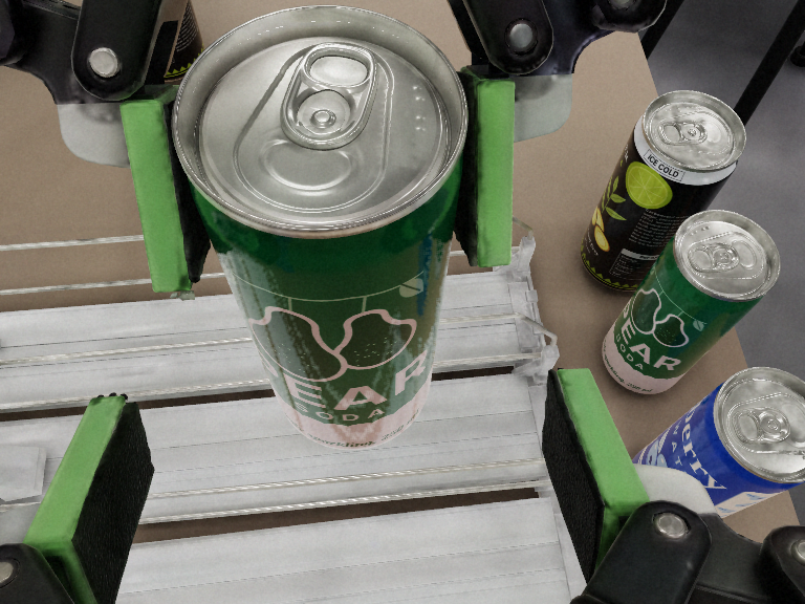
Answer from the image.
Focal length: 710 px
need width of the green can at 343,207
4.9 centimeters.

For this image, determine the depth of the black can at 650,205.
39.2 centimeters.

